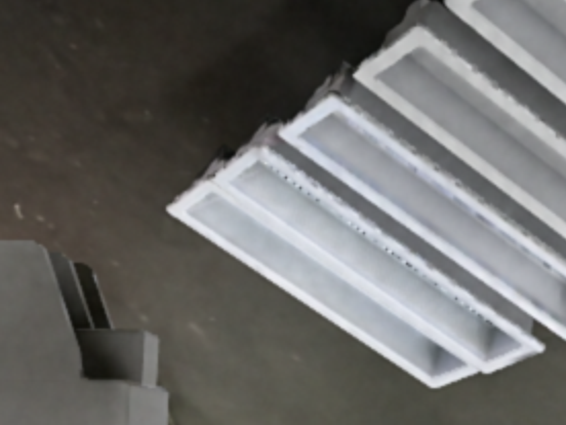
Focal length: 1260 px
[INFO] the narrow white container at 261,245 distance to camera (centimeters): 49.1
[INFO] farther object (point 255,317 | point 31,265): point 255,317
[INFO] est. distance the narrow white container at 261,245 to point 169,313 (centimeters): 14.8
[INFO] point 85,179 or point 441,21 farther away: point 85,179
[INFO] depth excess of point 345,374 over point 341,255 (centimeters): 14.6
[INFO] point 169,313 camera depth (centimeters): 62.7
[INFO] est. distance point 255,317 to point 341,255 (centimeters): 14.0
